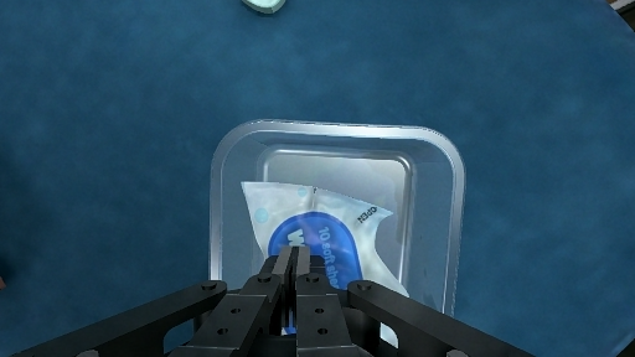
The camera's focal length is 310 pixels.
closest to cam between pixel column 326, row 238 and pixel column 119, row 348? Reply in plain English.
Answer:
In the comparison between pixel column 326, row 238 and pixel column 119, row 348, the closer to the camera is pixel column 119, row 348.
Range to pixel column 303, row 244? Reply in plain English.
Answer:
Looking through the camera, pixel column 303, row 244 is about 15.8 cm away.
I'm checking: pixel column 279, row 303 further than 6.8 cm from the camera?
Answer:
Yes.
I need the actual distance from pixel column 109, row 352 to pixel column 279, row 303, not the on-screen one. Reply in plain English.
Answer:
The vector from pixel column 109, row 352 to pixel column 279, row 303 has a length of 5.1 cm.
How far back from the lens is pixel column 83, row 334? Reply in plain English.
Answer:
The camera is separated from pixel column 83, row 334 by 8.0 cm.
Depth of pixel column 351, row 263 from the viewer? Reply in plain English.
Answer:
The depth of pixel column 351, row 263 is 15.9 cm.
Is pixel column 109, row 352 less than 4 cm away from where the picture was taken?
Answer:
No.
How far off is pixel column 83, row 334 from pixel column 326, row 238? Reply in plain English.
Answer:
The vector from pixel column 326, row 238 to pixel column 83, row 334 has a length of 10.2 cm.
